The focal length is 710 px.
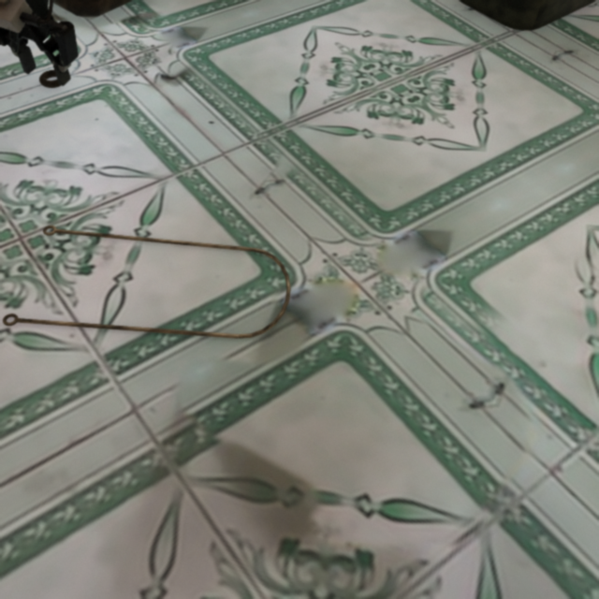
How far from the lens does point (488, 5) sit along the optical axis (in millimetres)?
1271

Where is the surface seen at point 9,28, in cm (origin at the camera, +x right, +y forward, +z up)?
(-36.3, 89.1, 33.9)

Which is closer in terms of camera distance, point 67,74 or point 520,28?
point 67,74

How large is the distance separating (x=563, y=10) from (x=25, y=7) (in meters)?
0.92

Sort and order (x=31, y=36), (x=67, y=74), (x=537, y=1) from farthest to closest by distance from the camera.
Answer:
(x=537, y=1) → (x=67, y=74) → (x=31, y=36)

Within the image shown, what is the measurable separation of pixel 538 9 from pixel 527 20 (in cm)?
2.5

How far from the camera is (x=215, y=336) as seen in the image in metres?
0.79

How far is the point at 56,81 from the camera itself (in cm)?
108.7

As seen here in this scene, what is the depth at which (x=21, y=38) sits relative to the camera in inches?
41.00

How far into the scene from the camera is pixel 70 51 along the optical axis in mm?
1015

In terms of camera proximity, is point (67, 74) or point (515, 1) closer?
point (67, 74)

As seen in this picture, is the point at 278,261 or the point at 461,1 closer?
the point at 278,261

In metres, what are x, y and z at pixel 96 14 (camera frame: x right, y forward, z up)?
(-0.342, 1.203, 0.481)

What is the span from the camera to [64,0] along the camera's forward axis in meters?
1.20

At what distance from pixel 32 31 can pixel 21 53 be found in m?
0.07

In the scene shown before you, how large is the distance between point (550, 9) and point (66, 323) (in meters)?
0.99

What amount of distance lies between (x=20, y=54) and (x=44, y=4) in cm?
11.5

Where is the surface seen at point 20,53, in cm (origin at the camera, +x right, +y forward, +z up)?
(-41.6, 105.9, 36.5)

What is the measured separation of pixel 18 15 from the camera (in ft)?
2.89

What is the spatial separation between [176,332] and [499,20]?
0.87m

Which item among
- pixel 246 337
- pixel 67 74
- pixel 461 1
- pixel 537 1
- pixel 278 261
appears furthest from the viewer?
pixel 461 1

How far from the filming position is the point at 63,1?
3.944 feet

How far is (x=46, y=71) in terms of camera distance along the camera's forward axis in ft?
3.62
